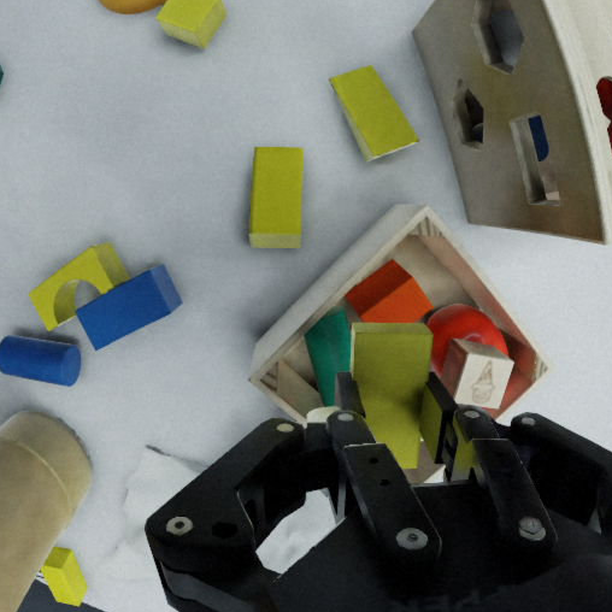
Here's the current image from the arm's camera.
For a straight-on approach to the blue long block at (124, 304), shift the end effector 5.6 inches left and 0.9 inches up.
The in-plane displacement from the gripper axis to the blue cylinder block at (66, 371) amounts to 7.8 inches left and 1.0 inches down.
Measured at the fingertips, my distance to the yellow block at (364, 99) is 7.0 inches.
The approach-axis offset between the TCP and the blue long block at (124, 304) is 3.2 inches.
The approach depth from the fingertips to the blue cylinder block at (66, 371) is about 3.3 inches.
